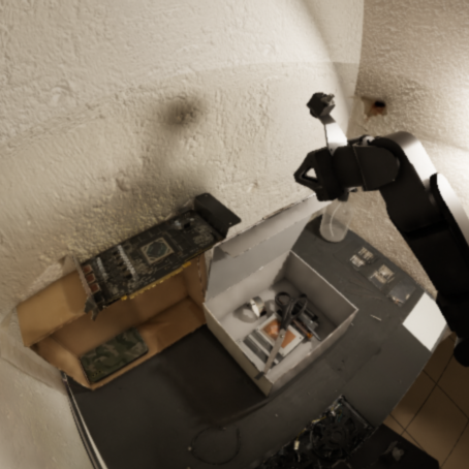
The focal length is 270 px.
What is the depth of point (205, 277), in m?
0.479
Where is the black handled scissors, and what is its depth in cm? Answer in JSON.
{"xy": [287, 319], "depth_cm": 54.5}
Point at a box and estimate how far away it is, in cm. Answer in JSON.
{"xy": [233, 273], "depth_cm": 47.3}
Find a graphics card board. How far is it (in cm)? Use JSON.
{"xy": [165, 252], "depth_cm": 39.5}
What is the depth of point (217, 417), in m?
0.454
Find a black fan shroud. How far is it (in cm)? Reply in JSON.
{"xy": [341, 437], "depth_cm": 38.8}
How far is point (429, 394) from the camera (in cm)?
99.2
